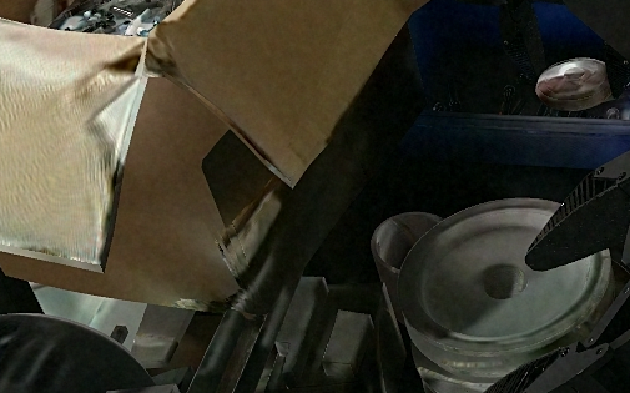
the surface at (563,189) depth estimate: 1.37 m
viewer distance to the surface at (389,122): 1.25 m
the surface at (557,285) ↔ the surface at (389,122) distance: 0.21 m
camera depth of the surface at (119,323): 2.31 m
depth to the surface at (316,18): 1.07 m
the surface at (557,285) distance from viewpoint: 1.13 m
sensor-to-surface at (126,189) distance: 1.09 m
